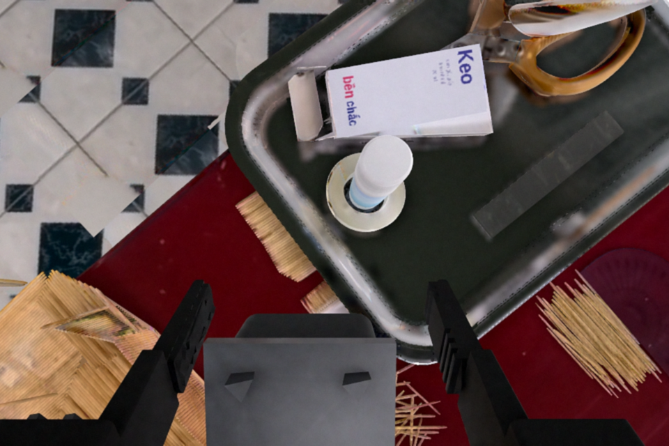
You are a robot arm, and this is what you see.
To aim directly at the white glue carton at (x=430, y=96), the end effector must shift, in its own camera frame, up.
The left-right offset of the protractor at (x=651, y=281) with respect to the end effector is 0.21m to the right.
In the end effector's own frame, reaching the toothpick at (x=601, y=347) takes a move of 0.18m to the right, 0.09m down and 0.06m forward.
With respect to the gripper tips, the lateral displacement of the gold handled scissors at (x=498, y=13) is 0.11m to the right.
